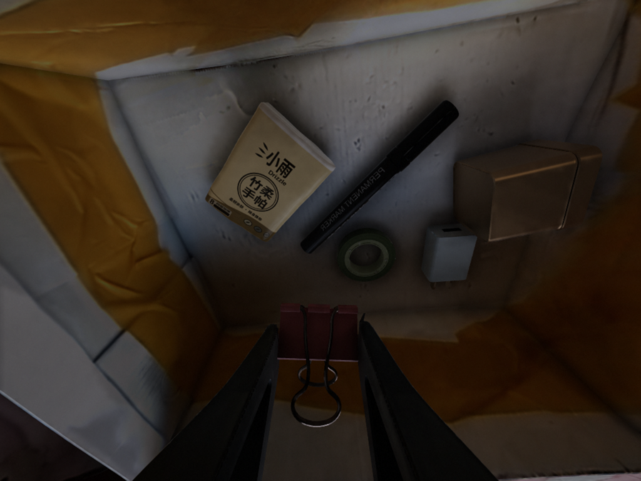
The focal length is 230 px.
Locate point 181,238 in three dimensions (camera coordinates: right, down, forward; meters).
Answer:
(-0.118, -0.002, 0.191)

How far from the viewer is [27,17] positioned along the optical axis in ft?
0.224

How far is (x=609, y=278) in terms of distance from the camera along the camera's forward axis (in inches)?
5.24

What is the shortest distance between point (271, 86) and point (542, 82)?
0.166m

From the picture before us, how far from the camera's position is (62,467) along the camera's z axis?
279mm

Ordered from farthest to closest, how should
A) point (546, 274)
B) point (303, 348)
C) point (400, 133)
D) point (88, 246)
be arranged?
point (546, 274)
point (400, 133)
point (88, 246)
point (303, 348)

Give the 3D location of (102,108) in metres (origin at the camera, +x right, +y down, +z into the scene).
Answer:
(-0.129, -0.078, 0.134)

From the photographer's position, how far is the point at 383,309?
231mm

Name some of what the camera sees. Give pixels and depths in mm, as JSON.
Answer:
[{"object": "black marker", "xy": [387, 168], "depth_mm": 150}, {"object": "green tape roll", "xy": [363, 276], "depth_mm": 197}, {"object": "cream tissue pack", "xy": [284, 172], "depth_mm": 141}, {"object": "phone charger", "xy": [449, 264], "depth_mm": 178}, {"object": "gold box", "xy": [518, 189], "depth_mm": 123}]

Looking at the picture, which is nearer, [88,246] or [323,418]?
[88,246]

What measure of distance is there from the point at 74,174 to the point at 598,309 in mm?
308

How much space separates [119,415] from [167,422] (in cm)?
4.2

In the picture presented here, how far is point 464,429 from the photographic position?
144 mm

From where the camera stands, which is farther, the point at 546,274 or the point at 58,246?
the point at 546,274

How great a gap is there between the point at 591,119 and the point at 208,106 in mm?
240

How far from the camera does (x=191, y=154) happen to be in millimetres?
160

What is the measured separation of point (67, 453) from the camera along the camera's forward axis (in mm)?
283

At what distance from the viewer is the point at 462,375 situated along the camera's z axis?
0.567 ft
